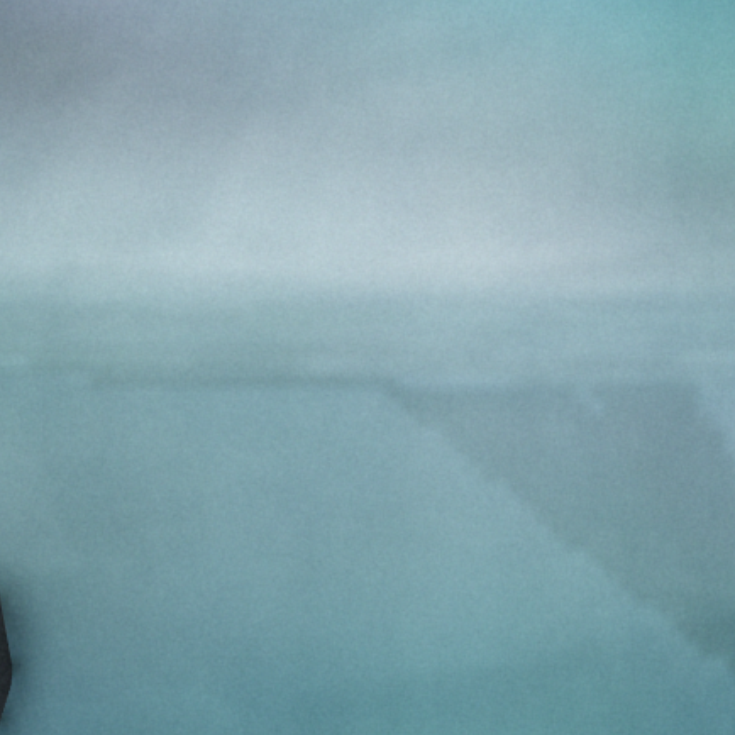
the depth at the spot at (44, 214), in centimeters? 11.5
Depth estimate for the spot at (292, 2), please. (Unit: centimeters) 13.2
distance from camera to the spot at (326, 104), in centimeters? 12.2
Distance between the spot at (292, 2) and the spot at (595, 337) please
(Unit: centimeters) 6.1
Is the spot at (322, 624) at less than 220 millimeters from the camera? Yes
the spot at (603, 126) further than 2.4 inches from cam Yes
